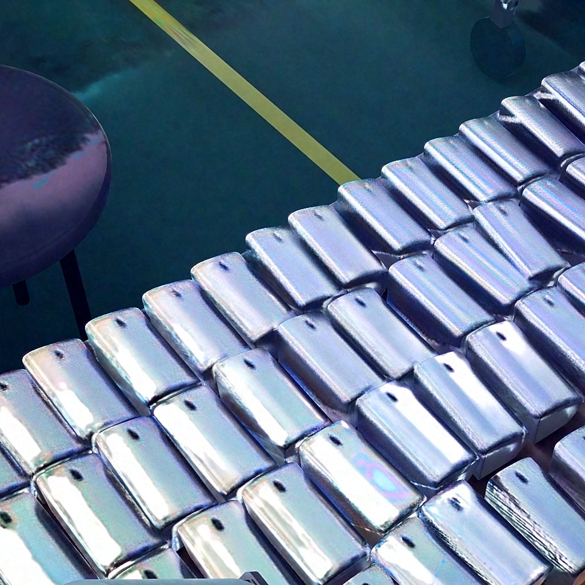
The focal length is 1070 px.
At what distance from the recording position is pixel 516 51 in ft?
6.537

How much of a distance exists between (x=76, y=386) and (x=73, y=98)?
0.766m

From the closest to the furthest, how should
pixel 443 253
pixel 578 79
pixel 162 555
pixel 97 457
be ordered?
pixel 162 555 → pixel 97 457 → pixel 443 253 → pixel 578 79

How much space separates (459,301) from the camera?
642 mm

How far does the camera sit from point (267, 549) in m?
0.531

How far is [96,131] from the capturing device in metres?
1.242

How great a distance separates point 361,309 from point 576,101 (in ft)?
0.859

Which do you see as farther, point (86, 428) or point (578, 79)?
point (578, 79)

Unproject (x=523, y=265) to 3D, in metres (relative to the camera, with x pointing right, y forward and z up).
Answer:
(0.144, 0.664, 0.017)

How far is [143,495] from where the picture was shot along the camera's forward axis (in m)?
0.538

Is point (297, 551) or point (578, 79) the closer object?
point (297, 551)

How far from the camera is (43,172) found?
3.890 ft

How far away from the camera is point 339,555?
0.529 metres

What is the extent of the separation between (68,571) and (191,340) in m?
0.149

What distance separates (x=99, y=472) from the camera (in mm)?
550

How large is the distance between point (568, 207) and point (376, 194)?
0.127 metres

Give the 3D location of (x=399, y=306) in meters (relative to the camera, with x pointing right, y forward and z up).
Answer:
(0.067, 0.666, -0.009)

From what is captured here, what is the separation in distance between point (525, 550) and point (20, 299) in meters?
1.192

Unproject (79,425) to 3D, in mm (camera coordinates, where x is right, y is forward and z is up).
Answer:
(-112, 561, -70)

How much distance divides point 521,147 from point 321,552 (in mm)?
343

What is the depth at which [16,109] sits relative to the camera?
124.7cm

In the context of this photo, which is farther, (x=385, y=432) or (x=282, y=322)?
(x=282, y=322)

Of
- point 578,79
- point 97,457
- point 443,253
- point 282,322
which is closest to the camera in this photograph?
point 97,457
